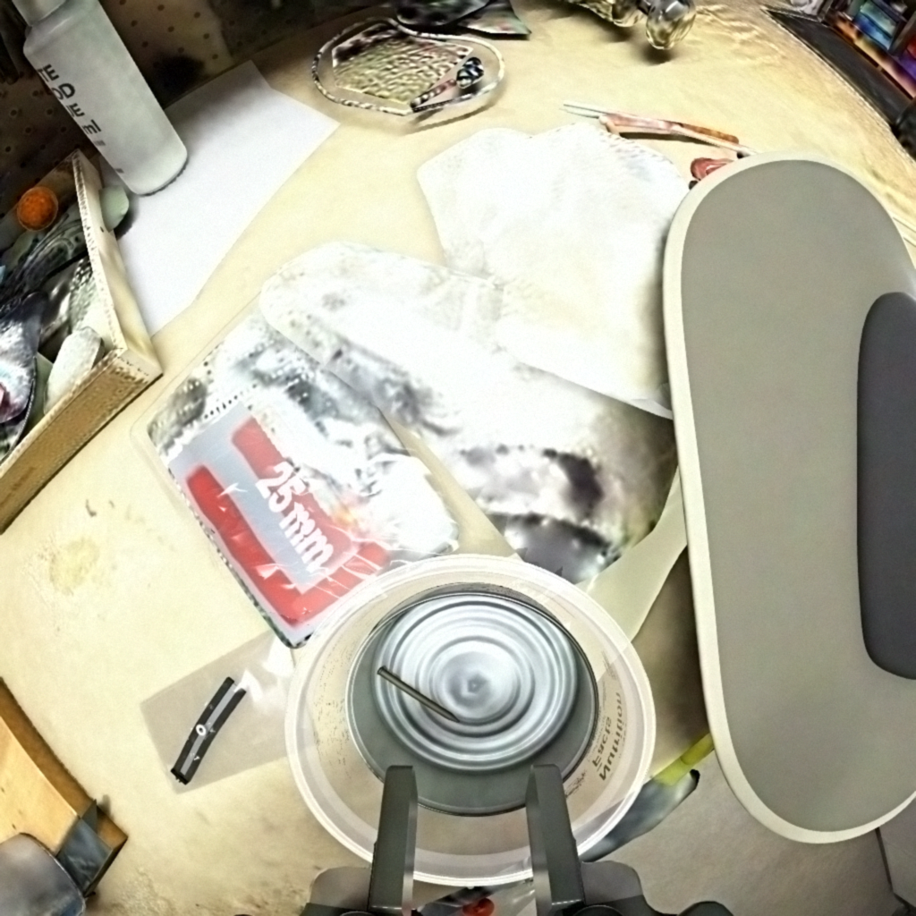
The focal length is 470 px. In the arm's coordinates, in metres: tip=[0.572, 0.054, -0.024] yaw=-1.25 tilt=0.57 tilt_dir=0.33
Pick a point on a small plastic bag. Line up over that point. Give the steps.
Small plastic bag: pixel (208, 709)
Going straight down, the gripper lands at: (468, 698)
Error right in the picture ≈ -0.122 m
Error up in the picture ≈ -0.021 m
Picture right, in the arm's axes = (cos(yaw), sin(yaw)) = (cos(-1.25), sin(-1.25)) = (0.315, -0.949)
Picture up, in the arm's axes = (-sin(yaw), cos(yaw)) = (0.949, 0.315)
Move = error right * picture right + error up * picture up = -0.122 * (0.315, -0.949) + (-0.021) * (0.949, 0.315) = (-0.058, 0.109) m
Target = tip + move = (0.572, 0.054) + (-0.058, 0.109) = (0.514, 0.163) m
Distance to move = sqrt((-0.058)^2 + 0.109^2) = 0.123 m
Lined up before the move (within 0.02 m)? 0.123 >= 0.02, so no
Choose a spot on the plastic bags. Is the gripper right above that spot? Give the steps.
Plastic bags: pixel (552, 433)
Going straight down, the gripper lands at: (468, 698)
Error right in the picture ≈ 0.033 m
Error up in the picture ≈ 0.106 m
Picture right, in the arm's axes = (cos(yaw), sin(yaw)) = (cos(-1.25), sin(-1.25)) = (0.315, -0.949)
Picture up, in the arm's axes = (-sin(yaw), cos(yaw)) = (0.949, 0.315)
Move = error right * picture right + error up * picture up = 0.033 * (0.315, -0.949) + 0.106 * (0.949, 0.315) = (0.111, 0.002) m
Target = tip + move = (0.572, 0.054) + (0.111, 0.002) = (0.683, 0.056) m
Distance to move = sqrt(0.111^2 + 0.002^2) = 0.111 m
Lined up (within 0.02 m)? 0.111 >= 0.02, so no
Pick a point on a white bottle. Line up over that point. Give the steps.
White bottle: pixel (121, 90)
Going straight down, the gripper lands at: (468, 698)
Error right in the picture ≈ -0.200 m
Error up in the picture ≈ 0.301 m
Picture right, in the arm's axes = (cos(yaw), sin(yaw)) = (cos(-1.25), sin(-1.25)) = (0.315, -0.949)
Picture up, in the arm's axes = (-sin(yaw), cos(yaw)) = (0.949, 0.315)
Move = error right * picture right + error up * picture up = -0.200 * (0.315, -0.949) + 0.301 * (0.949, 0.315) = (0.223, 0.285) m
Target = tip + move = (0.572, 0.054) + (0.223, 0.285) = (0.795, 0.339) m
Distance to move = sqrt(0.223^2 + 0.285^2) = 0.362 m
Lined up before the move (within 0.02 m)? 0.362 >= 0.02, so no
